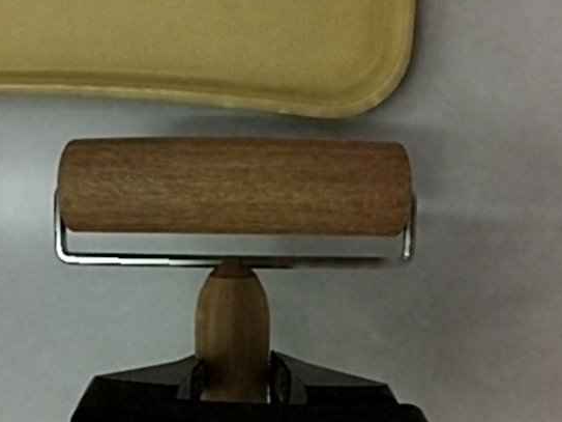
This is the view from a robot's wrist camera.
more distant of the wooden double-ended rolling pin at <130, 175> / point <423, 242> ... Point <423, 242>
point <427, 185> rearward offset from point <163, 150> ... 7.1 centimeters
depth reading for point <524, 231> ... 20.9 centimeters
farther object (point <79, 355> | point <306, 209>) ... Point <79, 355>
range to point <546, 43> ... 19.6 centimeters
